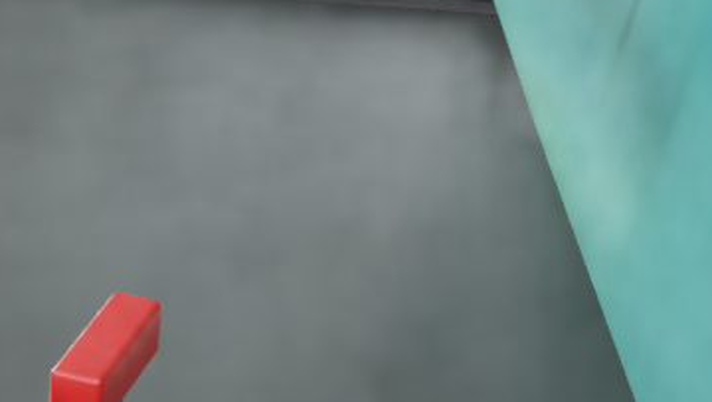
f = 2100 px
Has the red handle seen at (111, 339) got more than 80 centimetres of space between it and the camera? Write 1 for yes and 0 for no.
0
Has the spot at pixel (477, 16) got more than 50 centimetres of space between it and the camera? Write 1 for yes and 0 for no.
1
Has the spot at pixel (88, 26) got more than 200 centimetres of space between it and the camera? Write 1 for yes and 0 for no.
0
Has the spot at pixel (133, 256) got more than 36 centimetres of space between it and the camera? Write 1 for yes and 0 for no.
1
